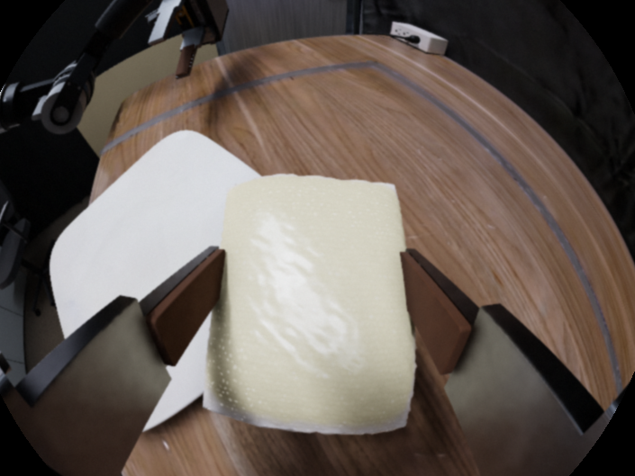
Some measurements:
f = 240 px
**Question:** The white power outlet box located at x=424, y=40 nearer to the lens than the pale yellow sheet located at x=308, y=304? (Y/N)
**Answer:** N

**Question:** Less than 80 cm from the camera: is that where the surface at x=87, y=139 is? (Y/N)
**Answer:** N

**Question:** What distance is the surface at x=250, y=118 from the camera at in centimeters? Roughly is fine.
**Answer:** Its depth is about 24 cm.

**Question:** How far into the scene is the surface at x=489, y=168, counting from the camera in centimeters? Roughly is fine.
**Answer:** Close to 21 cm.

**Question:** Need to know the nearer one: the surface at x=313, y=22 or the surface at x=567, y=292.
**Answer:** That would be the surface at x=567, y=292.

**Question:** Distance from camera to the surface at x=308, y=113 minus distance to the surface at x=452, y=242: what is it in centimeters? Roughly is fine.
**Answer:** The surface at x=308, y=113 is farther by 8 cm.

